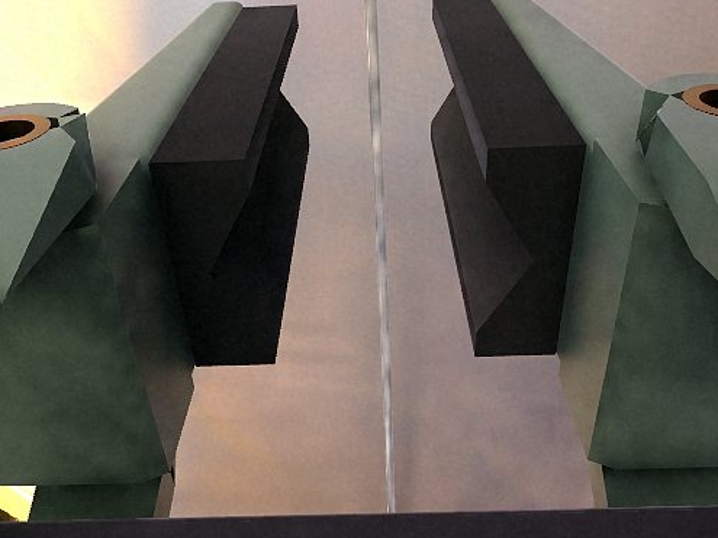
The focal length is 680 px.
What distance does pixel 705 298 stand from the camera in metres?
0.045

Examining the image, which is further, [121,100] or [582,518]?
[121,100]

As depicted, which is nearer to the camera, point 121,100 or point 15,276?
point 15,276

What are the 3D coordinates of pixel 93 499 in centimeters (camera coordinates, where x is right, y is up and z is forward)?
(-2.1, -1.8, 5.5)

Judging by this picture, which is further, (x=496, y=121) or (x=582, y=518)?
(x=496, y=121)

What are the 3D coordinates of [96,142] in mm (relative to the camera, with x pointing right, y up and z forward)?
(-21, 10, 54)

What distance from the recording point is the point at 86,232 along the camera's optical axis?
0.140 feet

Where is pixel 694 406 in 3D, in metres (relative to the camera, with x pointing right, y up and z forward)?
(0.025, -0.010, 0.050)

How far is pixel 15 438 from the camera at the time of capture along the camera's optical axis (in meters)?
0.052

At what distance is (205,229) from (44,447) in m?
0.021

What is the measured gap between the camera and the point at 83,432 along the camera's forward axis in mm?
52

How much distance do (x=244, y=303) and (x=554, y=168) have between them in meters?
0.029

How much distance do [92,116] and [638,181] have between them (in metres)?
0.045

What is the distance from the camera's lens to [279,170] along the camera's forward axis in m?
0.084

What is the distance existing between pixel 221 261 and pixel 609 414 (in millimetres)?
35

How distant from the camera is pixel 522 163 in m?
0.053

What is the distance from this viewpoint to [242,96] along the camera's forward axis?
64 millimetres

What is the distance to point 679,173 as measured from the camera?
0.126 ft

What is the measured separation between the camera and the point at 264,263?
0.226 ft

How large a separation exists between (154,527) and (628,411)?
0.038m
